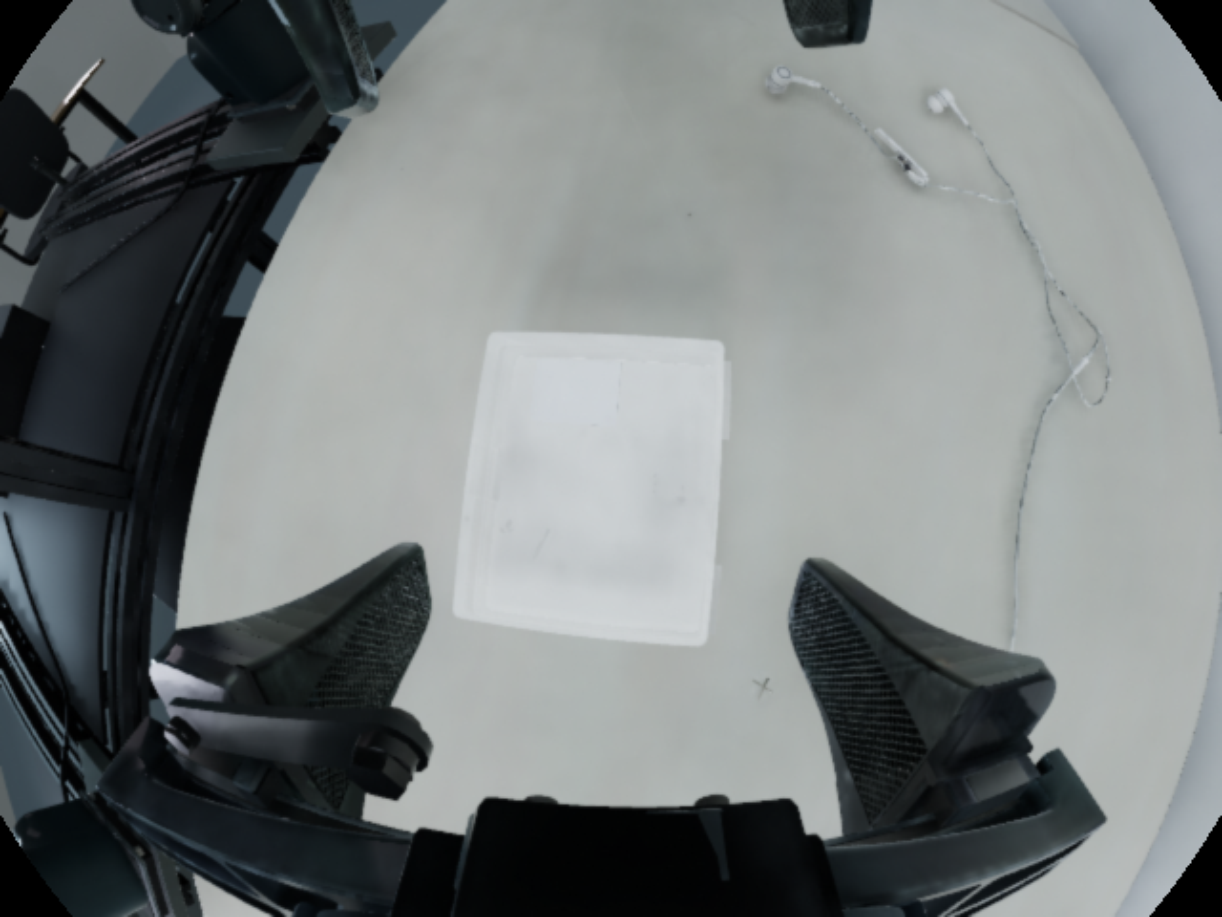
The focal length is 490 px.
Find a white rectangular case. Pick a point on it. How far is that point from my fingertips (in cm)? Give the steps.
Where the fingertips would meet: at (612, 585), depth ≈ 12.0 cm
White rectangular case: at (634, 503), depth ≈ 16.2 cm
Forward = object depth - fingertip depth = 16.2 - 12.0 = 4.2 cm
Right of the fingertips ≈ 0.8 cm
Down from the fingertips ≈ -1.7 cm
Distance = √(forward² + right² + down²) = √(4.2² + 0.8² + (-1.7)²) = 4.6 cm
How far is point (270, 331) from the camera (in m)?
0.225
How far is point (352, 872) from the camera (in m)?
0.028
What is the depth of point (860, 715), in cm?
8.0
